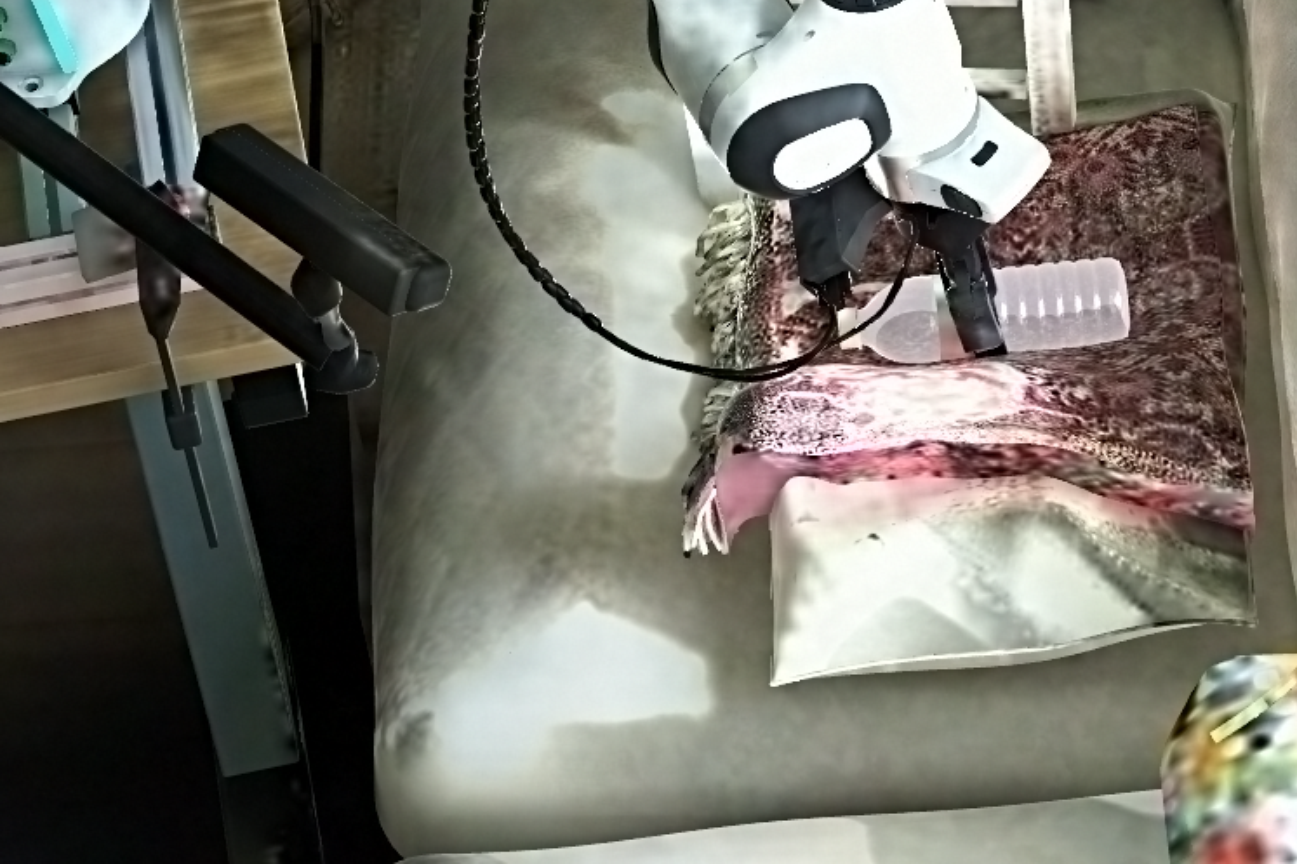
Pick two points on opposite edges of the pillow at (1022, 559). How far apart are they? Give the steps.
Actual size: about 32.5 cm
Edges: (770, 582), (1249, 540)
Apparent size = sqrt((1249 - 770)^2 + (582 - 540)^2) = 481 px
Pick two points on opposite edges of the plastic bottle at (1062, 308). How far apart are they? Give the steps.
Actual size: about 6.0 cm
Edges: (1058, 262), (1066, 347)
Apparent size = sqrt((1066 - 1058)^2 + (347 - 262)^2) = 85 px
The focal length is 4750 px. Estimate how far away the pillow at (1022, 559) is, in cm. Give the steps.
Depth = focal length * actual size / apparent size = 4750 * 32.5 / 481 = 320.9 cm
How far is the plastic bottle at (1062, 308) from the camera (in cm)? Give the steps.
Depth = focal length * actual size / apparent size = 4750 * 6.0 / 85 = 335.3 cm
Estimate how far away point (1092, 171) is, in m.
3.43
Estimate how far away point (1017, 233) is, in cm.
339.4
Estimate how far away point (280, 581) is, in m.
3.80
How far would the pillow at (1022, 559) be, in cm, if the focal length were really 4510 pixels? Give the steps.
Depth = focal length * actual size / apparent size = 4510 * 32.5 / 481 = 304.7 cm
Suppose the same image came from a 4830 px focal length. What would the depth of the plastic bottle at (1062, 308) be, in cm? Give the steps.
Depth = focal length * actual size / apparent size = 4830 * 6.0 / 85 = 340.9 cm
